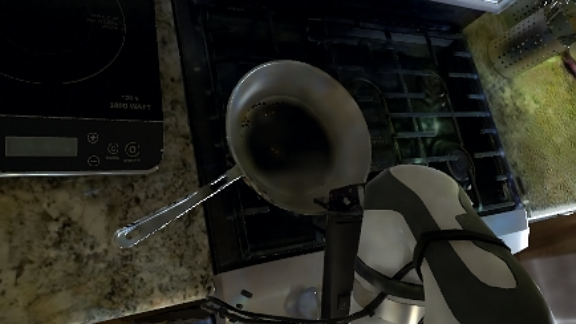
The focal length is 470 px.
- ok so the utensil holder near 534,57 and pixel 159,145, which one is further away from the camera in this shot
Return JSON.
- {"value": "utensil holder near 534,57"}
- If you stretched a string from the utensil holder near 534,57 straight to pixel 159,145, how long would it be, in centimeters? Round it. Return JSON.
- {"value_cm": 96}
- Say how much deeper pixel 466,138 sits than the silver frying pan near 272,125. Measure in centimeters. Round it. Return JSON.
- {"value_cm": 30}
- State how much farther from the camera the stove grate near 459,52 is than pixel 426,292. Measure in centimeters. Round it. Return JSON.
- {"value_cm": 83}
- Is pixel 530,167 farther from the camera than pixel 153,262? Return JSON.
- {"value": true}
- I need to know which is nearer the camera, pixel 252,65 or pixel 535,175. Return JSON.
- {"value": "pixel 252,65"}
